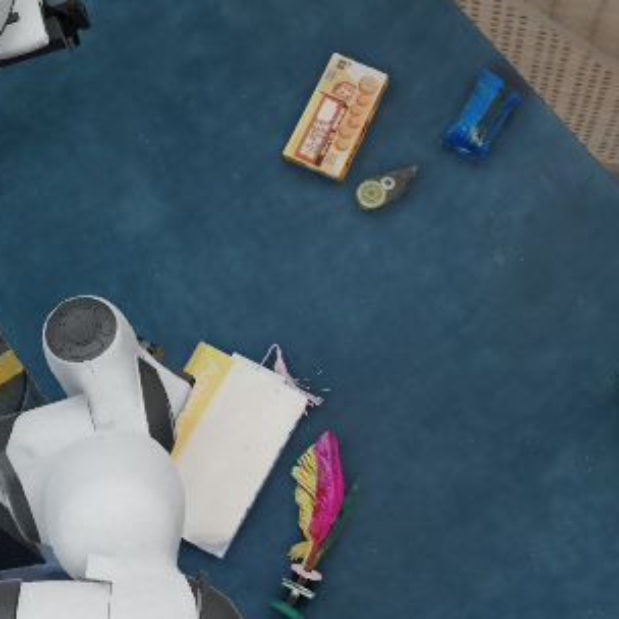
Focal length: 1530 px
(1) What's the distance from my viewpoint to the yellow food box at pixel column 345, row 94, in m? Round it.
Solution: Around 1.9m.
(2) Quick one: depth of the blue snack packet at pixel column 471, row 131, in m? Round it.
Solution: Roughly 1.9m.
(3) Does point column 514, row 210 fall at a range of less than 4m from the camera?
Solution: Yes.
